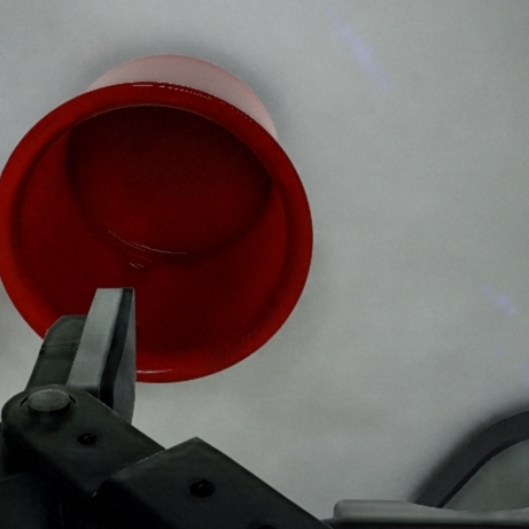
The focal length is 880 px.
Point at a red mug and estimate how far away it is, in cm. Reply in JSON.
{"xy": [171, 133], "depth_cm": 31.9}
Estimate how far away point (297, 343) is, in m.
0.35
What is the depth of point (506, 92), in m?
0.31
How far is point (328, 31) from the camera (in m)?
0.30
